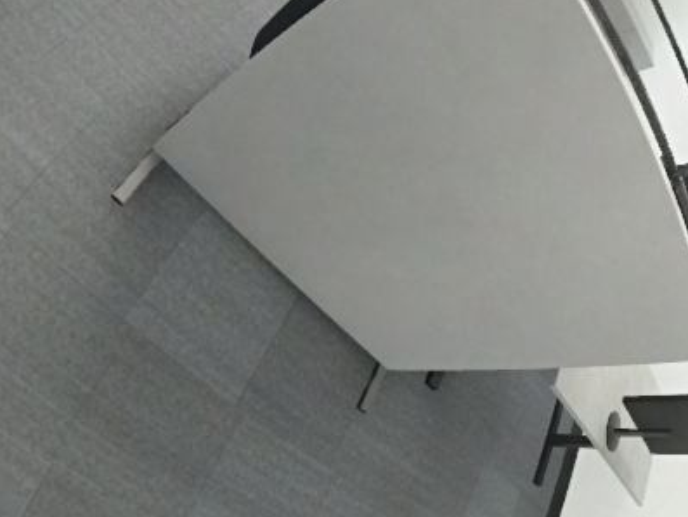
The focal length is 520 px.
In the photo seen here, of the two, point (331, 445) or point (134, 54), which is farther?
point (331, 445)

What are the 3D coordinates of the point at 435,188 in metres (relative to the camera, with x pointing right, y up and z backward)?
(0.221, 0.170, -1.230)

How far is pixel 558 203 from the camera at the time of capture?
1086mm

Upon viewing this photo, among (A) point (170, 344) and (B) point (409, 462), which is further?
(B) point (409, 462)

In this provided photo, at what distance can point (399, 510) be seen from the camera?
2.169 meters

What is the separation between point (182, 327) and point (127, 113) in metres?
0.751

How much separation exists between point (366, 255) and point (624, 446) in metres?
1.810

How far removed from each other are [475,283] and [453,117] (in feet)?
1.881

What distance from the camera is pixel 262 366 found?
183.9 centimetres

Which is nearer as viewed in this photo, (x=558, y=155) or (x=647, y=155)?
(x=647, y=155)

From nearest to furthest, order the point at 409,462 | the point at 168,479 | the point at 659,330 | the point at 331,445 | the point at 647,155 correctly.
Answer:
the point at 647,155, the point at 659,330, the point at 168,479, the point at 331,445, the point at 409,462

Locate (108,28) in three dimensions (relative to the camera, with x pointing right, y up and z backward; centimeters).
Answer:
(-84.4, 82.0, -159.8)

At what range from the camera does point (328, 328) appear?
2066 mm

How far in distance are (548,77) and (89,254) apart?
1.360 metres

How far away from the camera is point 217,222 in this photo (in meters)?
1.807

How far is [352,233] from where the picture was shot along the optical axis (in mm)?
1528

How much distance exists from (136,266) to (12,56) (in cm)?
82.4

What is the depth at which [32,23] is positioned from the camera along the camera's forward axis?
1.408 m

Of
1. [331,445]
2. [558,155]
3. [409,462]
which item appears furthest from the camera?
[409,462]

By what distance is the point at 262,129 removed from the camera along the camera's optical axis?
4.379 feet

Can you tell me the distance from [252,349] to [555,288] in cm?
106.2

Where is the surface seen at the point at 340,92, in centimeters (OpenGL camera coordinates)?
(-0.9, 37.1, -112.3)

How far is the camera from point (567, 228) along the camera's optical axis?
1129 mm
